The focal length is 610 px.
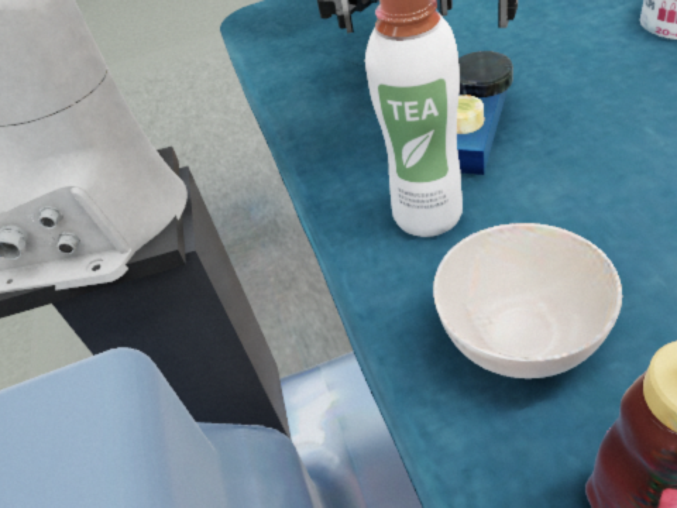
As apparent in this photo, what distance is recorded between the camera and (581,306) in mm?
422

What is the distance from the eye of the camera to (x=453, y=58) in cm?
42.1

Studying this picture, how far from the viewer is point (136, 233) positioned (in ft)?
1.805

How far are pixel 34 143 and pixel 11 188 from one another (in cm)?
4.9

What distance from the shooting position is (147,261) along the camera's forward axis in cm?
54.8

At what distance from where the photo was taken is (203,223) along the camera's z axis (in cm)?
66.0

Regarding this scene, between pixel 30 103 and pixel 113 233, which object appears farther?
pixel 113 233

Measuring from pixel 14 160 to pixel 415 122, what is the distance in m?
0.316

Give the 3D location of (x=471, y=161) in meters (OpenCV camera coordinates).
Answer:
(0.125, -0.086, 0.561)

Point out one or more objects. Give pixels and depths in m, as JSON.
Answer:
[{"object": "white bottle", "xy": [419, 123], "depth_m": 0.439}, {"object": "brown sauce bottle", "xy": [652, 477], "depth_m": 0.271}, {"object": "beige bowl", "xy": [499, 292], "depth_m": 0.453}]

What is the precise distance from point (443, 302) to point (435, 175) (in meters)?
0.113

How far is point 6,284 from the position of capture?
550 mm

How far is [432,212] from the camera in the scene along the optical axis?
0.500 m

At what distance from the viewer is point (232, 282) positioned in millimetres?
734

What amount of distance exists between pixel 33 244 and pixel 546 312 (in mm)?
431

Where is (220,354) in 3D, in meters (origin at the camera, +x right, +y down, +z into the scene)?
(-0.129, 0.111, 0.678)

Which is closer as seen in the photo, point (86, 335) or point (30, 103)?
point (30, 103)

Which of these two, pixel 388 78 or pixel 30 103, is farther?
pixel 30 103
